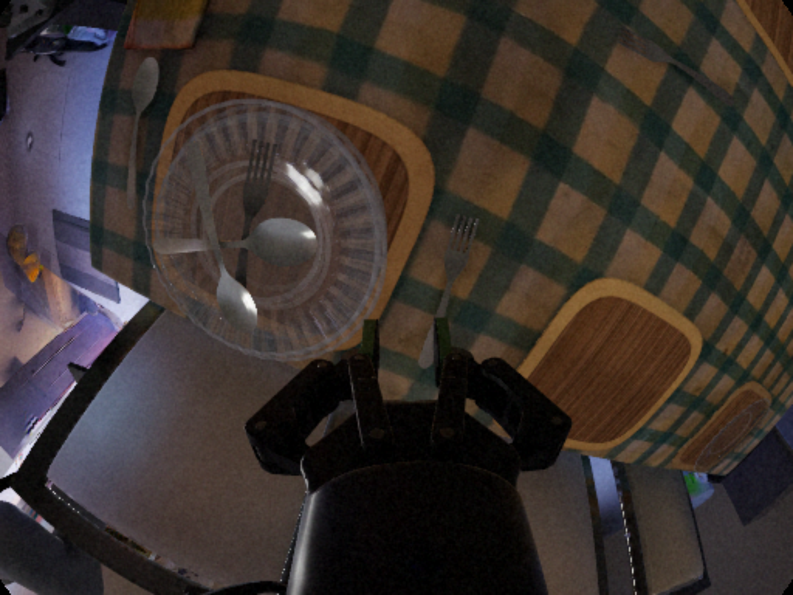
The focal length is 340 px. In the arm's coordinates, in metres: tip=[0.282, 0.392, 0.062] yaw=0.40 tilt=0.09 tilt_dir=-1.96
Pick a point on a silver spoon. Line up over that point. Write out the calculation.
Silver spoon: pixel (267, 244)
Spot straight below the gripper: (410, 269)
Gap right in the picture ≈ -0.111 m
Gap up in the picture ≈ 0.043 m
Picture right, in the arm's axes = (cos(yaw), sin(yaw)) = (cos(0.40), sin(0.40)) = (0.921, 0.389)
Picture up, in the arm's axes = (-sin(yaw), cos(yaw)) = (-0.389, 0.921)
Move = gap right × picture right + gap up × picture up = -0.111 × (0.921, 0.389) + 0.043 × (-0.389, 0.921) = (-0.119, -0.004) m
New position = tip + move = (0.282, 0.392) + (-0.119, -0.004) = (0.163, 0.388) m
Length of the move = √((-0.119)² + (-0.004)²) = 0.119 m
Lined up already (within 0.02 m)? 0.119 ≥ 0.02, so no
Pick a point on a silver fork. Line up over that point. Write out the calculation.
Silver fork: pixel (451, 257)
Spot straight below the gripper: (410, 269)
Gap right in the picture ≈ 0.037 m
Gap up in the picture ≈ 0.013 m
Picture right, in the arm's axes = (cos(yaw), sin(yaw)) = (cos(0.40), sin(0.40)) = (0.921, 0.389)
Picture up, in the arm's axes = (-sin(yaw), cos(yaw)) = (-0.389, 0.921)
Move = gap right × picture right + gap up × picture up = 0.037 × (0.921, 0.389) + 0.013 × (-0.389, 0.921) = (0.029, 0.026) m
New position = tip + move = (0.282, 0.392) + (0.029, 0.026) = (0.311, 0.418) m
Length of the move = √(0.029² + 0.026²) = 0.039 m
Lined up already (within 0.02 m)? 0.039 ≥ 0.02, so no
